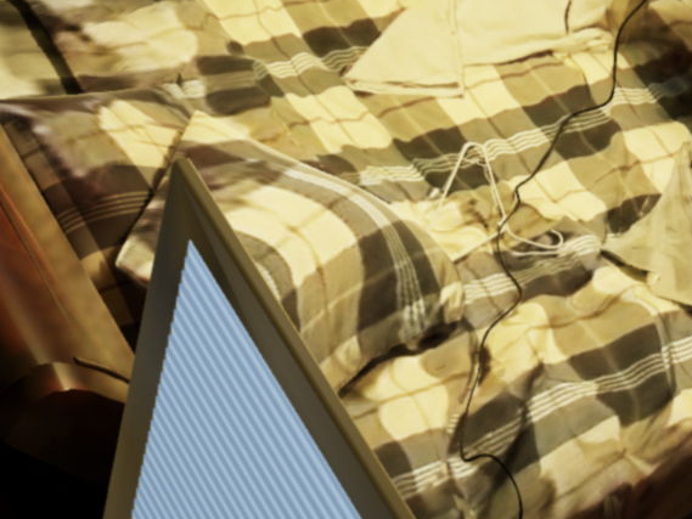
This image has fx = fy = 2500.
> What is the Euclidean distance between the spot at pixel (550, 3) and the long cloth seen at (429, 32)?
0.30 meters
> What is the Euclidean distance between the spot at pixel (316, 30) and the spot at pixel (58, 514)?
1.13 meters
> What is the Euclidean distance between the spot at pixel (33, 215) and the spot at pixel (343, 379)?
0.78 meters
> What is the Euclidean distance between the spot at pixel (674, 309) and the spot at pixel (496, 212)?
0.39 meters
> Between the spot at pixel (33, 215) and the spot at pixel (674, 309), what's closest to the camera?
the spot at pixel (33, 215)
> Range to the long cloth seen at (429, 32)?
4.98 meters
